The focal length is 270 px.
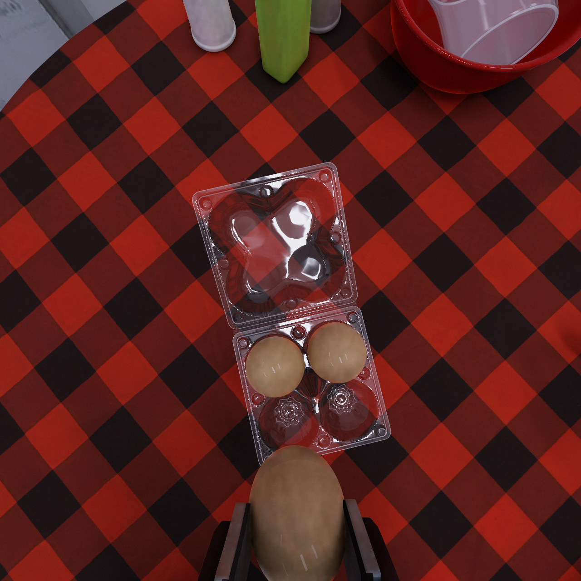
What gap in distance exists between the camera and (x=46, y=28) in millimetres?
756

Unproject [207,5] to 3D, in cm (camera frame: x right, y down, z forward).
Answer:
(-7.0, -23.8, 22.3)

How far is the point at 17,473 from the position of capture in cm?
23.4

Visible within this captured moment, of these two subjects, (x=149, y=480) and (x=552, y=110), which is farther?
(x=552, y=110)

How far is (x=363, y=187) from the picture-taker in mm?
252

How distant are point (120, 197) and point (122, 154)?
0.043 meters

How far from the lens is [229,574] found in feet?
0.281

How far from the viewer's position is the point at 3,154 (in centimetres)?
25.4

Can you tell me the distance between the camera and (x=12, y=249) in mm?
248

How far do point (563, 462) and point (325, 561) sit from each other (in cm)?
27.5

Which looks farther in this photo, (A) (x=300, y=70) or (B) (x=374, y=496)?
(A) (x=300, y=70)

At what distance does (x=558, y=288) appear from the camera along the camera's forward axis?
0.808 ft

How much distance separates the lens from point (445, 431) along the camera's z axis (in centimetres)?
23.7

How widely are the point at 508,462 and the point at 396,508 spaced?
107 mm

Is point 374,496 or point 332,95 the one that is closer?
point 374,496

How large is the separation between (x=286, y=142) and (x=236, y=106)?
6.0 cm

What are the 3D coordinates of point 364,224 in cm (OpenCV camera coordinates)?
(6.9, -6.1, 25.0)
